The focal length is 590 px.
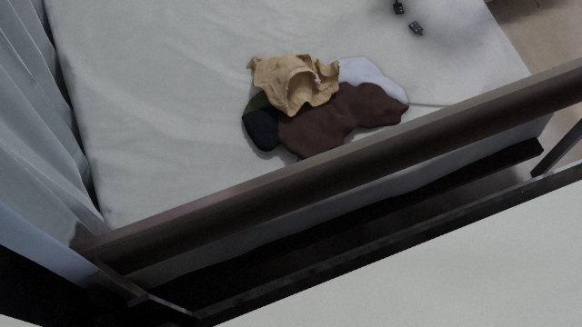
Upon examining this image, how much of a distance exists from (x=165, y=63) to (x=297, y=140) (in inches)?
21.67

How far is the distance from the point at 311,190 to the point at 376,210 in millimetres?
528

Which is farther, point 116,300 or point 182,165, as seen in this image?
point 182,165

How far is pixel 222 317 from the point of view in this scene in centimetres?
210.2

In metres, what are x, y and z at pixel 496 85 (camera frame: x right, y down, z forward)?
(0.682, -0.257, 1.965)

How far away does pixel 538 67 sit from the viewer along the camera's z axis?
8.056ft

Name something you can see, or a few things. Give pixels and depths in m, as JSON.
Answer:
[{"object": "tan shorts", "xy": [278, 77], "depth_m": 1.831}, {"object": "black clothing", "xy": [265, 124], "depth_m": 1.859}, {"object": "light grey clothing", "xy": [353, 74], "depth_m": 1.939}]

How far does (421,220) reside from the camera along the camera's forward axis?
2220mm

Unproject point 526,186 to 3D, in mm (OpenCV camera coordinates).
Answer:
(864, 85, 2183)

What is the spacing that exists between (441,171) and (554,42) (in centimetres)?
96.1

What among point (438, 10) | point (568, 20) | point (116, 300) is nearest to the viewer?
point (116, 300)

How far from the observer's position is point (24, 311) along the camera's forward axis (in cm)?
136.7

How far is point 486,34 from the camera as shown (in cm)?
204.3

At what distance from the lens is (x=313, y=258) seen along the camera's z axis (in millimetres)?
2174

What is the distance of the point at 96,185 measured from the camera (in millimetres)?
1842

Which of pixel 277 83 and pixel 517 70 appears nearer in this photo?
pixel 277 83

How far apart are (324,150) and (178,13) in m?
0.75

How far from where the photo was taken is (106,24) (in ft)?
6.82
